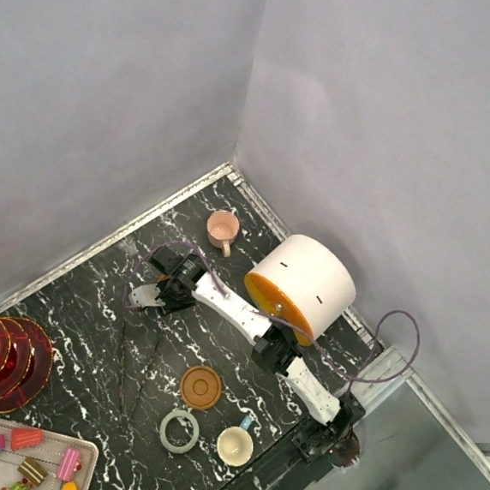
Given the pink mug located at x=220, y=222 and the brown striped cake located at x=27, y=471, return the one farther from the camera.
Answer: The pink mug lies farther out.
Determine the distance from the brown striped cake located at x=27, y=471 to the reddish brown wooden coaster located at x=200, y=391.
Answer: 17.7 inches
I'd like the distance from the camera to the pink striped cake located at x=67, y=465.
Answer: Approximately 44.9 inches.
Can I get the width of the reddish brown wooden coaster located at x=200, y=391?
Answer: roughly 4.3 inches
